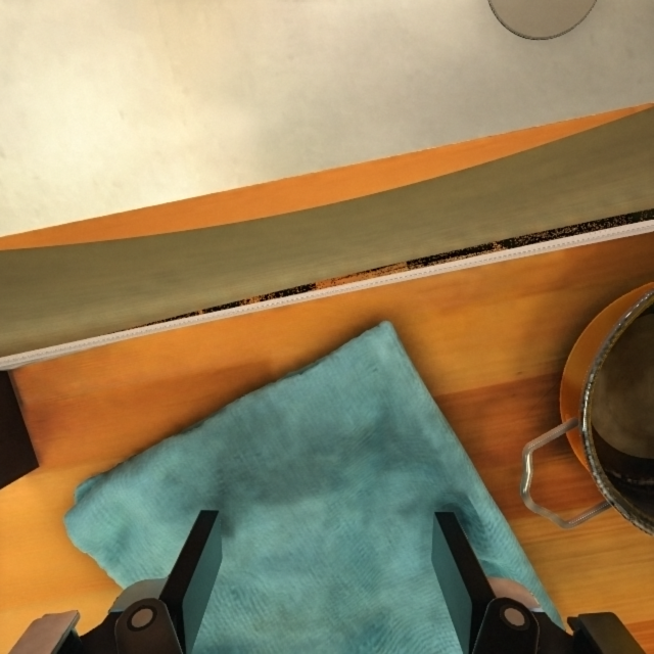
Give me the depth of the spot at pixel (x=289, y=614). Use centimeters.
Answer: approx. 15.4cm
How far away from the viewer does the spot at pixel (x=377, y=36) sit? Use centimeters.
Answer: approx. 65.9cm
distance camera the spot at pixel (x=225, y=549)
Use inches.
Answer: approx. 5.9in
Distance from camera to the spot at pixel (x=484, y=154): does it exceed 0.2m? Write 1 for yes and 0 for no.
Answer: 0
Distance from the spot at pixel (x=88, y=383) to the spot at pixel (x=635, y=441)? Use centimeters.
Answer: approx. 22.3cm
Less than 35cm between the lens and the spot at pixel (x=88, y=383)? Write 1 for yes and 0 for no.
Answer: 1
